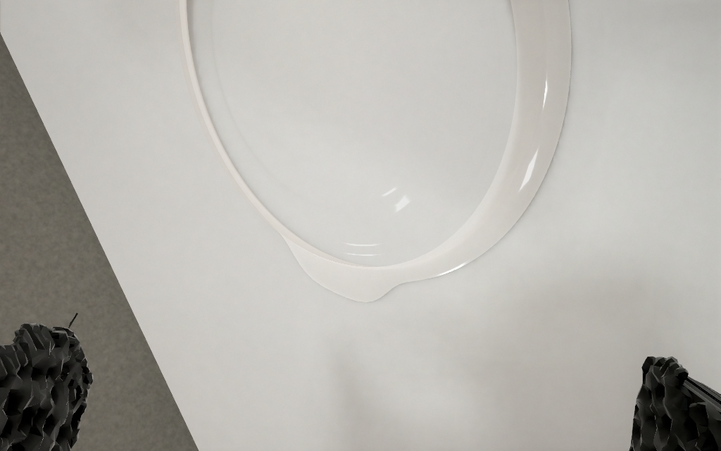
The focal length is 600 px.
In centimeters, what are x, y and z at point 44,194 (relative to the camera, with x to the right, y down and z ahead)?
(-17.7, -1.7, 33.8)

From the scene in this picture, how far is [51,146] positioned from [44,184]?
0.90 inches

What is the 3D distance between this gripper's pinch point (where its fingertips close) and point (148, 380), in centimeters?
29.4

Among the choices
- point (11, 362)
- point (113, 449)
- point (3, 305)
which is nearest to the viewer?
point (11, 362)

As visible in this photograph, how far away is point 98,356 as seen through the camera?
0.341 m

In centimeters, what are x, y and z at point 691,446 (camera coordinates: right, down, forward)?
(4.5, 3.0, 8.2)

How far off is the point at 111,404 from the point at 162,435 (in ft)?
0.120

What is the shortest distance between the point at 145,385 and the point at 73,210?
110mm

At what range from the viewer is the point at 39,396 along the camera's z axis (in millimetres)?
87

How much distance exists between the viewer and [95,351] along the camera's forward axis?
0.340 m

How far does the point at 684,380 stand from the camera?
3.41 inches

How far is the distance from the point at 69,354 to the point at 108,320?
27.4 centimetres

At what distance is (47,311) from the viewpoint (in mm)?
327

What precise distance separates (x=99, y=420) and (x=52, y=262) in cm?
9.1

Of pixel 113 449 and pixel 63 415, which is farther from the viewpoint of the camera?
pixel 113 449

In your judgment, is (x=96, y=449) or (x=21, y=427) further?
(x=96, y=449)

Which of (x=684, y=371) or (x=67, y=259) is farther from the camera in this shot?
(x=67, y=259)

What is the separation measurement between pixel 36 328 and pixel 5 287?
26.8cm

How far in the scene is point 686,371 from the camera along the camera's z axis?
0.086 m

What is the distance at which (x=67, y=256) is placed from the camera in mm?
340

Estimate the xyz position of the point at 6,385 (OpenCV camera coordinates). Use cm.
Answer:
(-4.7, 2.1, 8.0)

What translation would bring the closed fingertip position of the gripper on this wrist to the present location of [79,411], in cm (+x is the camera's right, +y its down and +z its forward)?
(-4.6, 0.6, 0.0)

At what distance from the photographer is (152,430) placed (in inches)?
13.92

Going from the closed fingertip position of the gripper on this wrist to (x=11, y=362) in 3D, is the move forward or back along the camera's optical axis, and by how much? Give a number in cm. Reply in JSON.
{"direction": "back", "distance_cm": 1.9}

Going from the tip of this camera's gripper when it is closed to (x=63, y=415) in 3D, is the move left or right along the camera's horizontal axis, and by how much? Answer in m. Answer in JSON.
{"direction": "left", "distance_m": 0.046}

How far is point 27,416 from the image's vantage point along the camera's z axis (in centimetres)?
8.6

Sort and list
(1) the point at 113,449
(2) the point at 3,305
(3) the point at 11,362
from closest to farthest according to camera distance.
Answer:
1. (3) the point at 11,362
2. (2) the point at 3,305
3. (1) the point at 113,449
